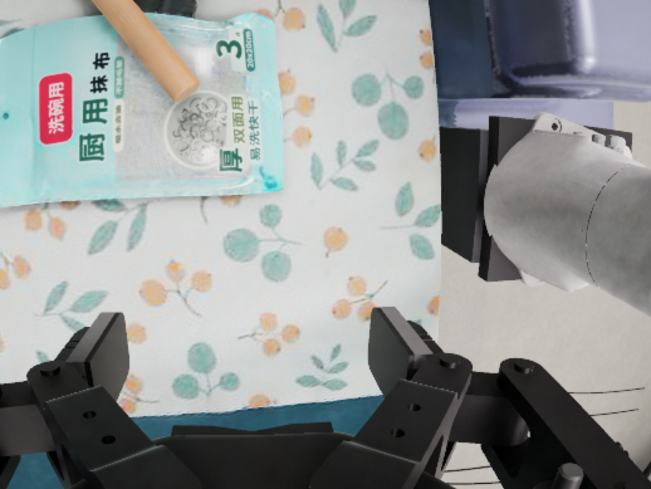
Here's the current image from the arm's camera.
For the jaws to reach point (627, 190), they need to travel 27.5 cm to the right, 4.0 cm up and 12.2 cm forward.
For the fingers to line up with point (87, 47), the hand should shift 13.8 cm to the left.
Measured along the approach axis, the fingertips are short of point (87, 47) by 27.0 cm.
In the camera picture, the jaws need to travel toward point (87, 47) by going up.
